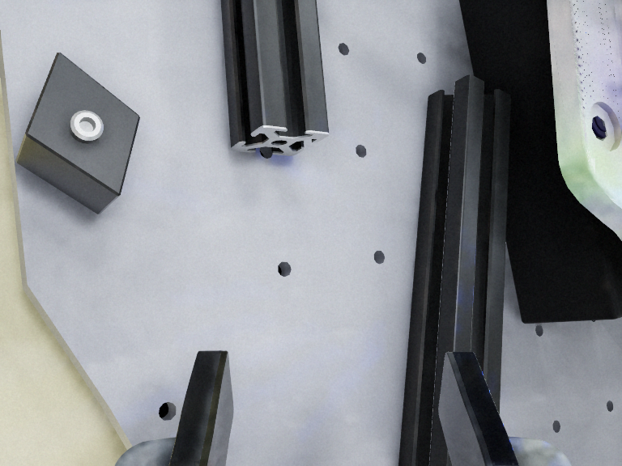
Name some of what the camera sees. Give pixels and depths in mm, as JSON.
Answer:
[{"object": "slotted rail", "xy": [284, 104], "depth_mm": 184}, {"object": "black block", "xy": [91, 146], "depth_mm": 149}]

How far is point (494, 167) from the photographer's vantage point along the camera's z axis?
0.230m

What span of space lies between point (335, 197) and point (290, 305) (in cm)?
4.5

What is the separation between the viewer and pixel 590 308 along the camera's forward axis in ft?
0.755

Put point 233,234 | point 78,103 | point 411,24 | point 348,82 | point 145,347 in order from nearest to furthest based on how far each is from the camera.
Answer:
point 78,103, point 145,347, point 233,234, point 348,82, point 411,24

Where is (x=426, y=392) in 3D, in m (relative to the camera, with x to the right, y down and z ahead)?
(0.042, 0.059, 0.215)

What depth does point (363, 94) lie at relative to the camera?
0.234 metres

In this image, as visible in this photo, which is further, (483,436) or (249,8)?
(249,8)

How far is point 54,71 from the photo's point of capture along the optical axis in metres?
0.148

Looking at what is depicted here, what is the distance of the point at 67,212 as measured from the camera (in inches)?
6.60

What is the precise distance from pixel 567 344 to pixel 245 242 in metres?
0.169

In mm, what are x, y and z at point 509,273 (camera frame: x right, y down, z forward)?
(89, 18, 261)

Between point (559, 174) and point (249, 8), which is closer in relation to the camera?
point (249, 8)

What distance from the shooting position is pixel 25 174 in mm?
164

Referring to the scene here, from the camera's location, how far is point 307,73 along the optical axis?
0.623 ft

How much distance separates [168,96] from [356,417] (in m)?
0.127

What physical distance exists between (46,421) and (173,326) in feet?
0.142

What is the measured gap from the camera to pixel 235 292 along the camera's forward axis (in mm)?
190
